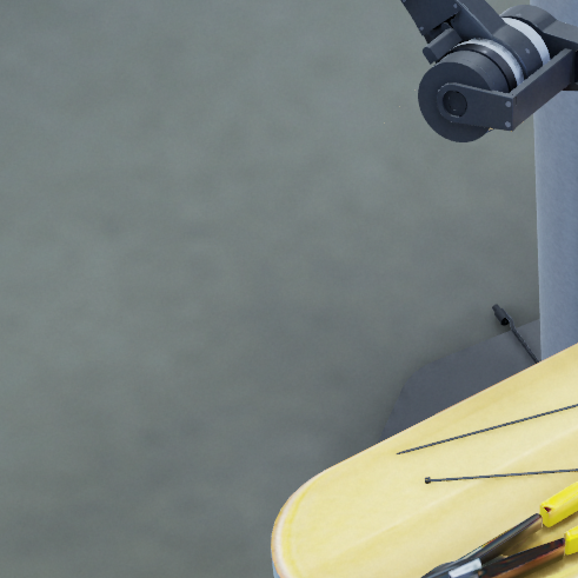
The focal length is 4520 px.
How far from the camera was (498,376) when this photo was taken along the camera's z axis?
16.681 ft

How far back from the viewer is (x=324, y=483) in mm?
4028

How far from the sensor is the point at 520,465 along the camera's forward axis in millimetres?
4028

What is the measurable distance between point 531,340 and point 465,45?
4.105 feet

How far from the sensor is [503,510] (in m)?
3.992

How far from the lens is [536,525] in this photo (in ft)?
12.964

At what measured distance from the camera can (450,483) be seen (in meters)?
4.019

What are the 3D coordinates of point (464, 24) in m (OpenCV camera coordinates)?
(0.152, -0.230, 3.918)

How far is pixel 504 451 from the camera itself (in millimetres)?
4042

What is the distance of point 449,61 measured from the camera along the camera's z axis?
3.874 meters

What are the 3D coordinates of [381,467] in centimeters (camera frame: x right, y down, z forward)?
(8.3, 16.0, 403.7)

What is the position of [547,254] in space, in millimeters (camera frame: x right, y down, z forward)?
(268, -35, 4668)

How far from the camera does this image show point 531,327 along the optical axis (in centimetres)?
513.3
